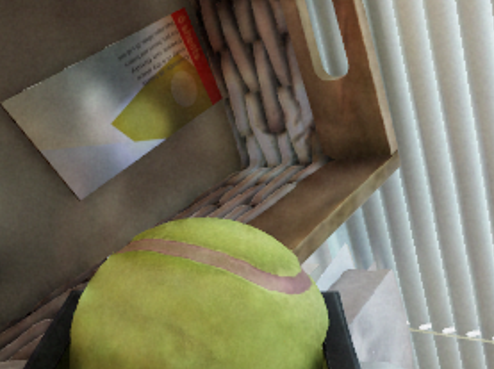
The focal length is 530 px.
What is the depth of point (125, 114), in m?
0.293
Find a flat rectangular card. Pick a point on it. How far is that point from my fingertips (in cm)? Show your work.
Where the fingertips would meet: at (206, 312), depth: about 14.8 cm
Flat rectangular card: at (84, 100), depth: about 27.4 cm
Ahead = object depth - fingertip depth = 27.4 - 14.8 = 12.6 cm
Right of the fingertips: about -7.4 cm
Down from the fingertips: about -8.2 cm
Straight-line distance = sqrt(ahead^2 + right^2 + down^2) = sqrt(12.6^2 + (-7.4)^2 + (-8.2)^2) = 16.8 cm
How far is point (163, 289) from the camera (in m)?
0.107
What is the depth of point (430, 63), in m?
0.342
